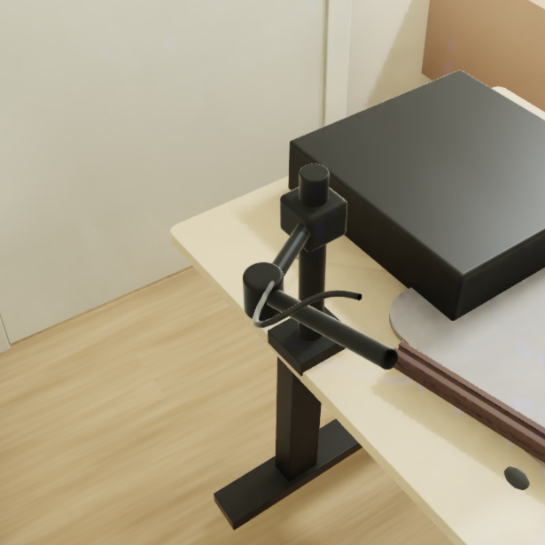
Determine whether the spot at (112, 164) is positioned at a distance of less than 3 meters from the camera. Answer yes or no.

yes

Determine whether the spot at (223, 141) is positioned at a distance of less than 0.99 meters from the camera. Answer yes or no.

no

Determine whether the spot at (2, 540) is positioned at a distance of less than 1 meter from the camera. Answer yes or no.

no

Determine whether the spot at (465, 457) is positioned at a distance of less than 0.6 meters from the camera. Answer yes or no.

no

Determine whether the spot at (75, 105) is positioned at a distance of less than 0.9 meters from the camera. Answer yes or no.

no

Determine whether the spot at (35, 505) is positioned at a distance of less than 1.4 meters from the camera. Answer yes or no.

no

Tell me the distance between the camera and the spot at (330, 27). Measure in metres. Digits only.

2.09

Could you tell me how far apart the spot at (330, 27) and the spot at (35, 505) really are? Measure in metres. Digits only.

1.25

